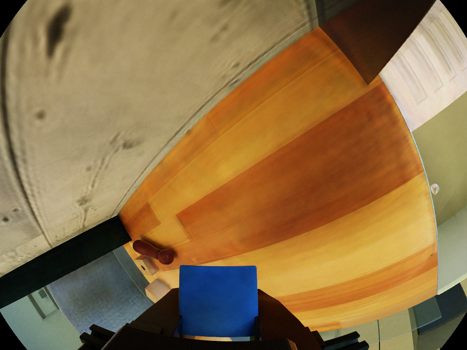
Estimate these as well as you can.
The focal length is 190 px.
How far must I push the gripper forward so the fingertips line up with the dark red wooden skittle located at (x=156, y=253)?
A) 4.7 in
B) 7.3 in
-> A
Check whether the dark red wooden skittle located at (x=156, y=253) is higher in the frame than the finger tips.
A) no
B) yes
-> B
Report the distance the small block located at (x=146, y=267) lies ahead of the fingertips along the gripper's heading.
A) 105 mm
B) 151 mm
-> B
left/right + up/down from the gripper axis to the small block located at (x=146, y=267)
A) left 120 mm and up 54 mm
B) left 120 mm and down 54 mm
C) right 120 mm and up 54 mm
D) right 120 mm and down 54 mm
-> B
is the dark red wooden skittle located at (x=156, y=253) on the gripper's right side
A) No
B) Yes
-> A
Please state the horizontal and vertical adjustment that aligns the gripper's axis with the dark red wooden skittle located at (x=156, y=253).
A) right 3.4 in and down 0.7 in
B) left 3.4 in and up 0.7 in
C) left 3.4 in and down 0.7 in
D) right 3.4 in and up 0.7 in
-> C
